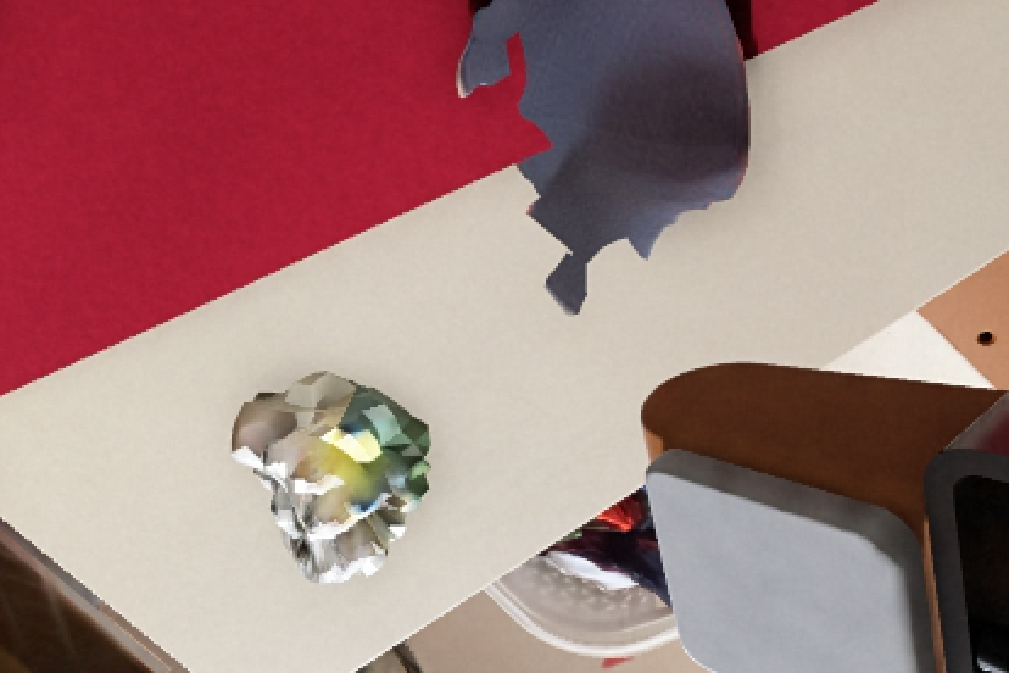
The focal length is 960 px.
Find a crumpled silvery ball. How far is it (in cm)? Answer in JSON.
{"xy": [347, 488], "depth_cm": 23.7}
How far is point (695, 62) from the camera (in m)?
0.177
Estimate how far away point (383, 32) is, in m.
0.199
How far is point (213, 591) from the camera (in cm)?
30.8
